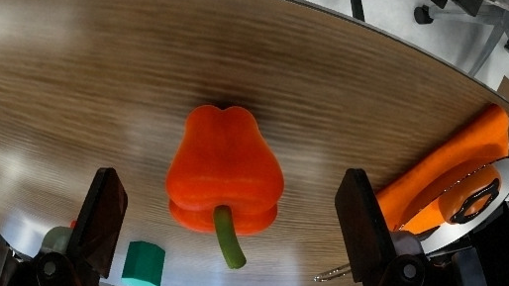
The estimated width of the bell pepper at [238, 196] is 40 mm.
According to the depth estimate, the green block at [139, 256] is 209 mm from the camera.
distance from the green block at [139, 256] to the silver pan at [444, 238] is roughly 297 mm
